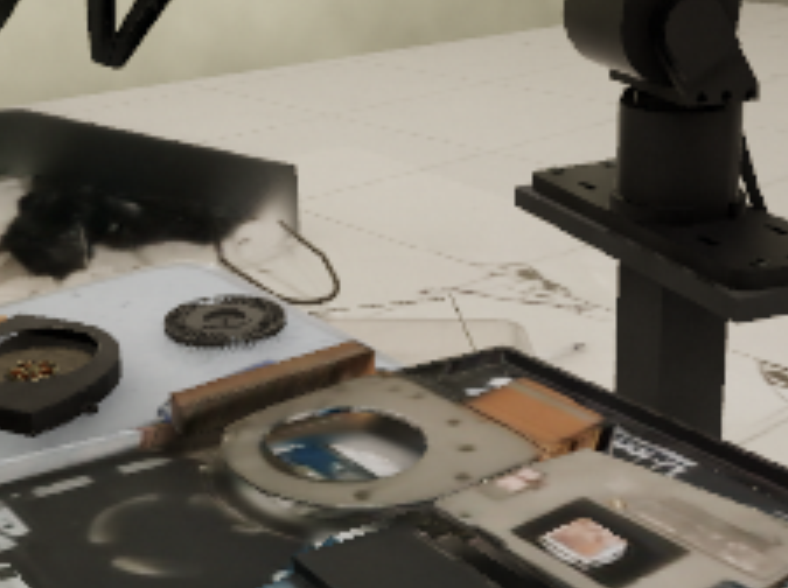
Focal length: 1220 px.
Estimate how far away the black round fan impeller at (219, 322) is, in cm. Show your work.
True size ≈ 5.9 cm
Edges: (164, 322), (287, 322)
Size in the image = 287 - 164 = 123 px
Depth = focal length * true size / size in the image = 1220 * 5.9 / 123 = 58.5 cm
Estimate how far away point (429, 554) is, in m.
0.34
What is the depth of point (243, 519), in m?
0.37
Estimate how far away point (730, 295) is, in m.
0.55
